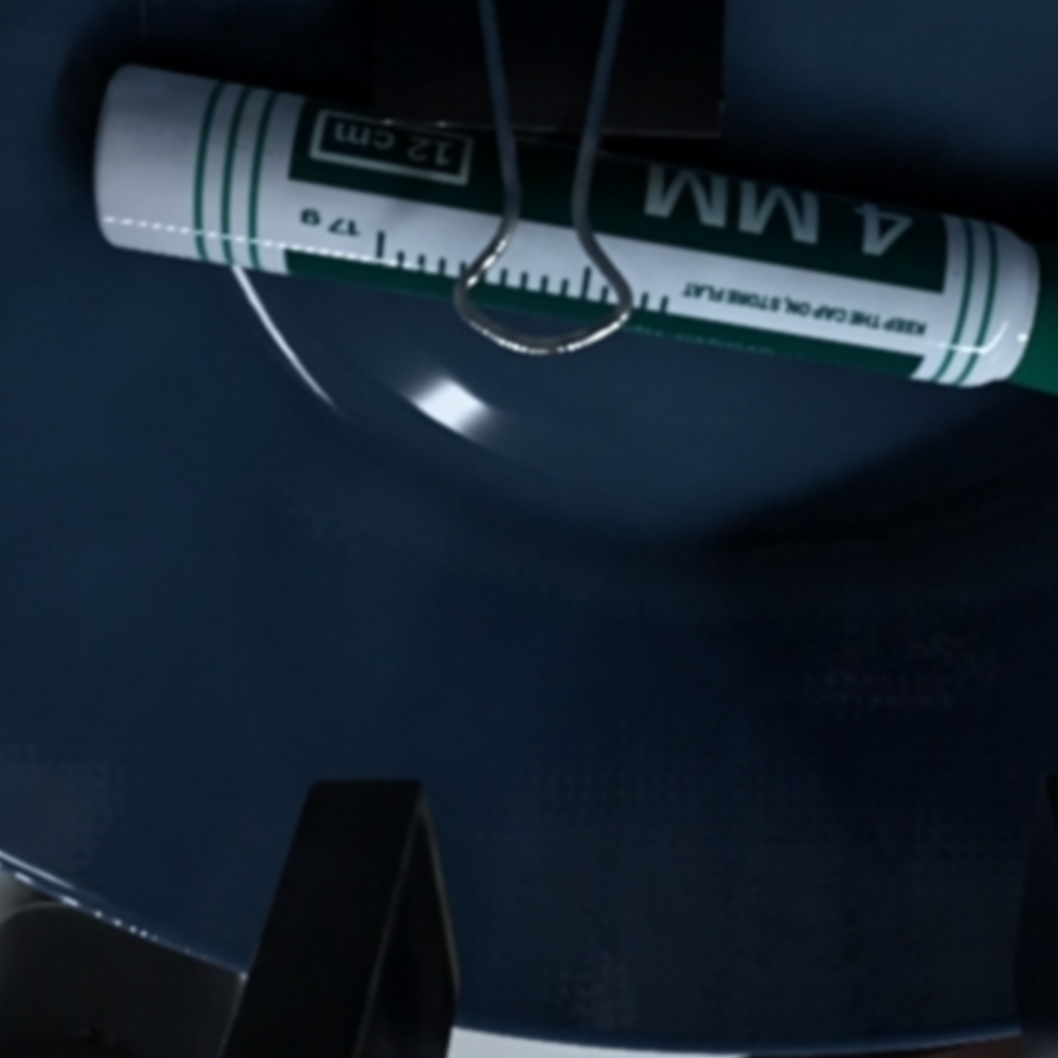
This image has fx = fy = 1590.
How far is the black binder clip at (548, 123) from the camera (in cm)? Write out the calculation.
True span ≈ 3.2 cm
Edges: (374, 120), (720, 127)
Apparent span = √((720 - 374)² + (127 - 120)²) = 346 px
Depth = focal length × true span / apparent span = 1590 × 3.2 / 346 = 14.7 cm
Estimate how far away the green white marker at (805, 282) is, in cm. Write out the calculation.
True span ≈ 1.7 cm
Edges: (792, 356), (822, 192)
Apparent span = √((822 - 792)² + (356 - 192)²) = 167 px
Depth = focal length × true span / apparent span = 1590 × 1.7 / 167 = 16.2 cm
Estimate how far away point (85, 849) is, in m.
0.170
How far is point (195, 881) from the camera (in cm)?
17.8
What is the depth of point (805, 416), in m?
0.198
